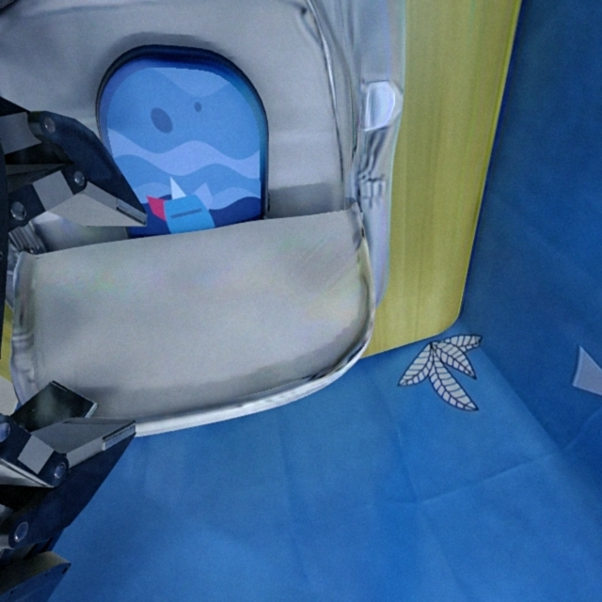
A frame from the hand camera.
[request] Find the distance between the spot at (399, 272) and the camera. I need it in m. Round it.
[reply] 0.45 m.
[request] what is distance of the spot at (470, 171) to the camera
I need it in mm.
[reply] 366 mm.
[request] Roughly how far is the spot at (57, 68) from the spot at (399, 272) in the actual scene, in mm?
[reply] 375 mm.
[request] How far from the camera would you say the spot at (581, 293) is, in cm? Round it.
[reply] 29 cm.
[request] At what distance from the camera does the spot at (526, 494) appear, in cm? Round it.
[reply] 39 cm.
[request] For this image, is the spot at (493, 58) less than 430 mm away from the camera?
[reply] Yep.
